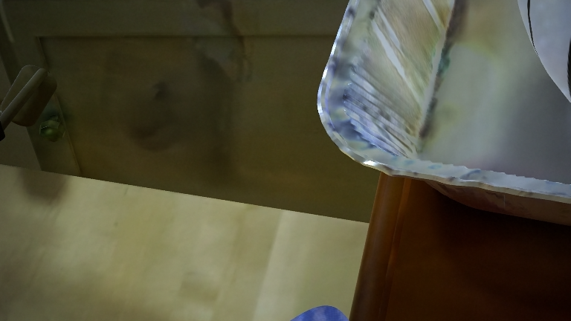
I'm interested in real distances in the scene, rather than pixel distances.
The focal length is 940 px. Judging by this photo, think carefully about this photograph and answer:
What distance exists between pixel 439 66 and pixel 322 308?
142 millimetres

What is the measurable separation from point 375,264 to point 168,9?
59.8 cm

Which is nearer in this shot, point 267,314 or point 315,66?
point 267,314

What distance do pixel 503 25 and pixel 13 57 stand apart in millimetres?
650

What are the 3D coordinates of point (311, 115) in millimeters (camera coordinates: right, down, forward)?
(29, -50, 1040)

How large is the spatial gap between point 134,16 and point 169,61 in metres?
0.07

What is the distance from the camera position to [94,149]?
1095mm

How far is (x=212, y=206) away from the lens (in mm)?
584

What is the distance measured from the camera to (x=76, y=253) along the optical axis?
0.56 metres

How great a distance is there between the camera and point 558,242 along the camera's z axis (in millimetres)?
372

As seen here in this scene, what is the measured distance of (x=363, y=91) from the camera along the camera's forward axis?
363mm

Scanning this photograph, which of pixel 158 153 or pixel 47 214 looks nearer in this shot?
pixel 47 214

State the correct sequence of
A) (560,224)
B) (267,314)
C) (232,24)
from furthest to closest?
1. (232,24)
2. (267,314)
3. (560,224)

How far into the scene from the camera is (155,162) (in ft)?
3.64

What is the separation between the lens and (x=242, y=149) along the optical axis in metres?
1.09

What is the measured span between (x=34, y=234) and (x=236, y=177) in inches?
22.09

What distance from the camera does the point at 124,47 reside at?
0.97 metres

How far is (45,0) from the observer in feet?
3.00

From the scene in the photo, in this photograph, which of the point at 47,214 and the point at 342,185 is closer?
the point at 47,214

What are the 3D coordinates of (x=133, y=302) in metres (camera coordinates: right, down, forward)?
(-0.087, 0.082, 0.541)

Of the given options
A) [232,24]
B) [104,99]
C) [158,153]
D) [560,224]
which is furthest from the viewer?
[158,153]

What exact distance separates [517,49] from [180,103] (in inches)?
24.84

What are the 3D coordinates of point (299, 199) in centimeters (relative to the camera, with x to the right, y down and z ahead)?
(1.7, 4.8, 115.7)
